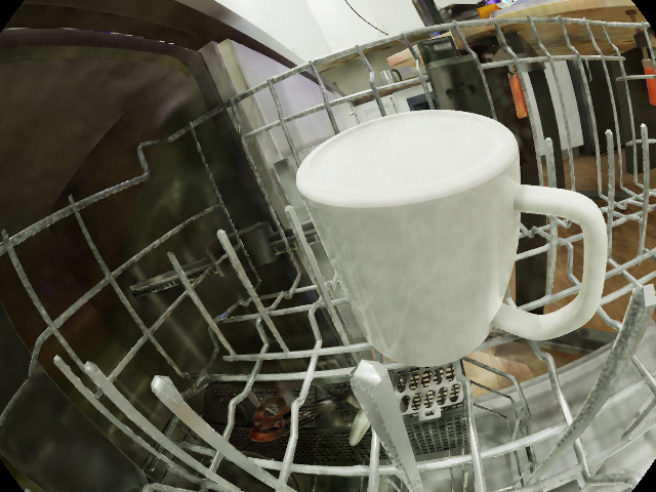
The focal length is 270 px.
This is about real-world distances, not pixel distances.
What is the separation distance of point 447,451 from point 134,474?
484 millimetres

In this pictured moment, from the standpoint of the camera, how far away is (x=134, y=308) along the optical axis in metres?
0.419

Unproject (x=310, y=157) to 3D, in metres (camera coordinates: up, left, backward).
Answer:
(0.036, 0.007, -0.106)

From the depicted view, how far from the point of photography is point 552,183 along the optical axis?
9.0 centimetres

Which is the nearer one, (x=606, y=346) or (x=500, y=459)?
(x=500, y=459)

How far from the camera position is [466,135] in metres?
0.082

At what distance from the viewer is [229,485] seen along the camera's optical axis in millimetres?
77

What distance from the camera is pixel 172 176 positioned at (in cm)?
28.5

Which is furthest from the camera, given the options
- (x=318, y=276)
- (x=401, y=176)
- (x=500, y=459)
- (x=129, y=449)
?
(x=129, y=449)

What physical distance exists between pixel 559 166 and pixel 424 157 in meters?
1.537

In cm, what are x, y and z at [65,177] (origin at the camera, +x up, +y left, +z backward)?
(11.7, 45.0, -29.3)

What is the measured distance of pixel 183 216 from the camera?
30.7 cm

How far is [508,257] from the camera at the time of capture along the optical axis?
78 millimetres

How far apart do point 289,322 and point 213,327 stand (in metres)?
0.196

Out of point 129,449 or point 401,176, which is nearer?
point 401,176

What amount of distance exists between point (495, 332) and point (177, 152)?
2.718 ft

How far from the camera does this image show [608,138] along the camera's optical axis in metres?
0.073

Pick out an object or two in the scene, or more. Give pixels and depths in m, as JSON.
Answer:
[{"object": "scissors", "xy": [254, 436], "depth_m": 0.283}, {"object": "white mug", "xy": [415, 232], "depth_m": 0.066}]
